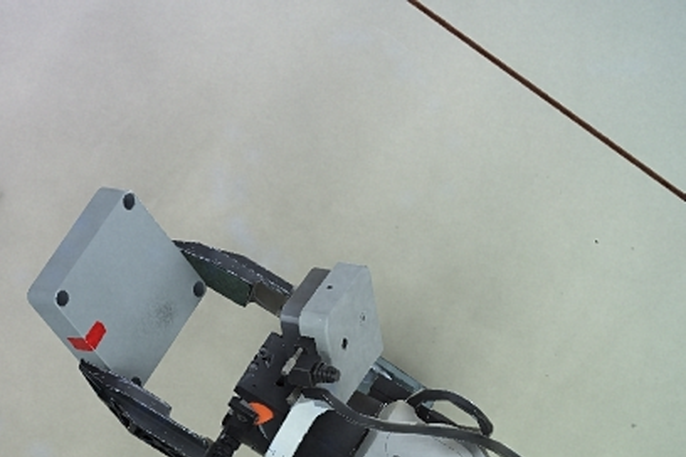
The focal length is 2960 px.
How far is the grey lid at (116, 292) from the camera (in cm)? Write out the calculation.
True span ≈ 7.8 cm
Endpoints: (74, 355), (161, 228)
Span in the image = √((161 − 74)² + (355 − 228)²) = 154 px
Distance = focal length × true span / span in the image = 2960 × 7.8 / 154 = 149.9 cm
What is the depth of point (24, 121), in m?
1.660
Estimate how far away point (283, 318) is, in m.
1.413
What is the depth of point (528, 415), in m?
1.619
